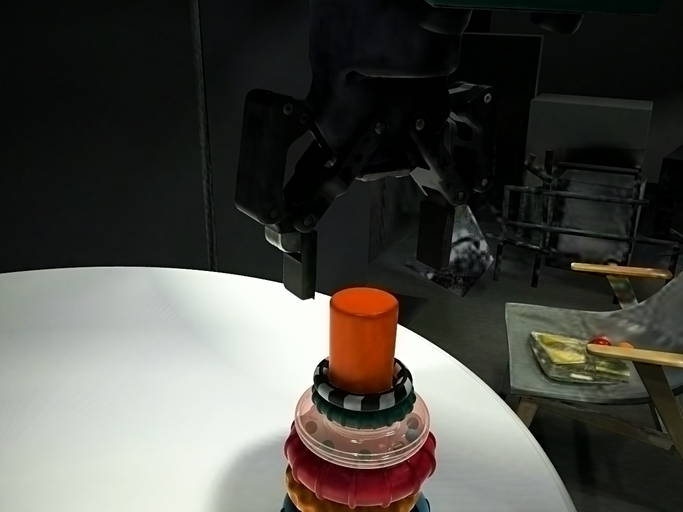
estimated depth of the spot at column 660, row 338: 2.1 meters
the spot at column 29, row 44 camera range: 1.5 meters
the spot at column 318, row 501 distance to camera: 0.4 meters
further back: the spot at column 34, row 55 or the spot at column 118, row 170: the spot at column 118, row 170
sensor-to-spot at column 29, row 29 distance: 1.5 meters
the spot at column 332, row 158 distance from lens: 0.3 meters
